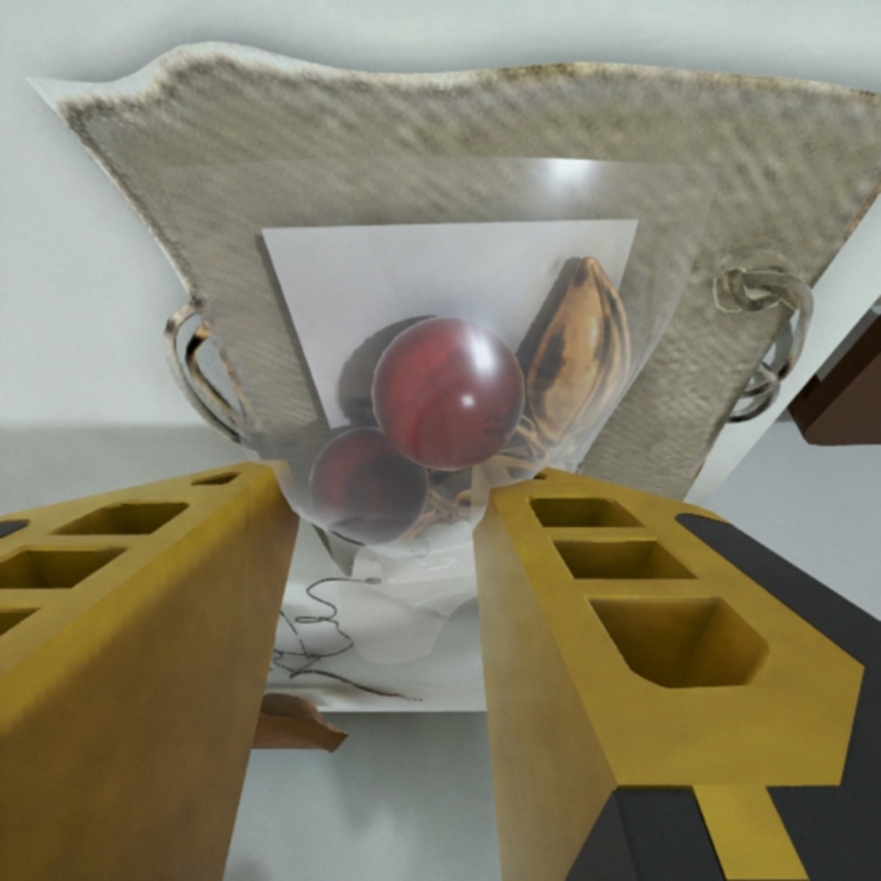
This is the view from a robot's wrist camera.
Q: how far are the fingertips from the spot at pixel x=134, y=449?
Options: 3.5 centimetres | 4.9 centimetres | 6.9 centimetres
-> 6.9 centimetres
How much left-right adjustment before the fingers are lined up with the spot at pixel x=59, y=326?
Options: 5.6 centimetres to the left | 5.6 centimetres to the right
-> 5.6 centimetres to the left
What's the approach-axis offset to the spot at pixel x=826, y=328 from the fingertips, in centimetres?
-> 1.4 centimetres
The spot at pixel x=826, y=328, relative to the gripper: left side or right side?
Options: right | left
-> right
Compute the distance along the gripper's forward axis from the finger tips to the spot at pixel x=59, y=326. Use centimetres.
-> 1.4 centimetres
